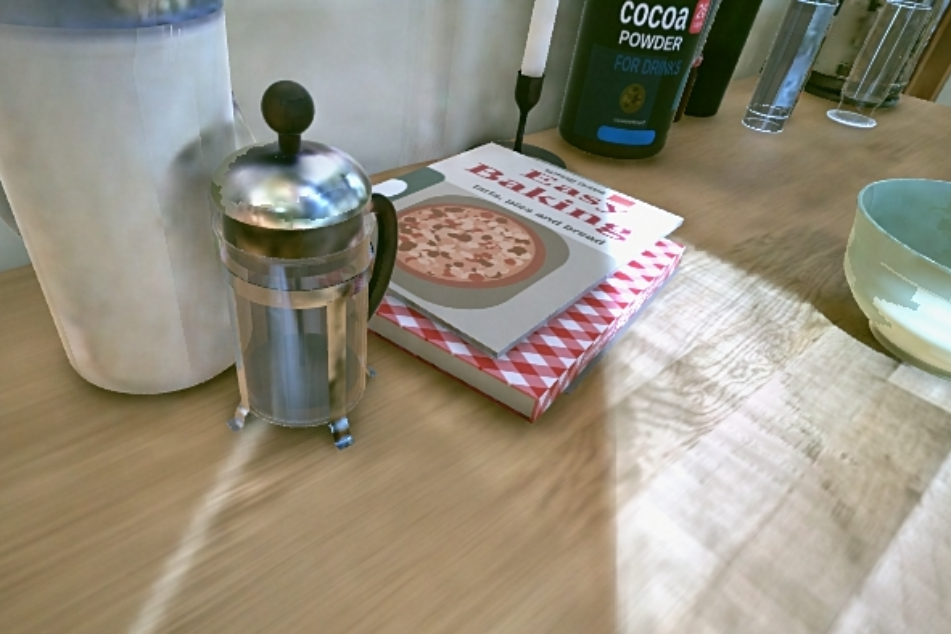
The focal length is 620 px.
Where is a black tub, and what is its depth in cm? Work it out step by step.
Location: (650, 58)
Opposite edges: (572, 60), (685, 85)
Size in pixels = sqrt((685 - 572)^2 + (85 - 60)^2) = 116 px
True size ≈ 12.4 cm
Depth = focal length * true size / size in pixels = 620 * 12.4 / 116 = 66.3 cm
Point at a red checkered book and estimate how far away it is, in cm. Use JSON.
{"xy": [551, 349], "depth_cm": 39.8}
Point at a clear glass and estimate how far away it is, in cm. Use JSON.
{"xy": [900, 39], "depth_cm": 83.1}
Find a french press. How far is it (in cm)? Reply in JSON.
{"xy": [316, 335], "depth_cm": 30.2}
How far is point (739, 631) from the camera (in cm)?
28.2
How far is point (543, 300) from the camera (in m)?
0.431
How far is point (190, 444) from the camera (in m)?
0.340
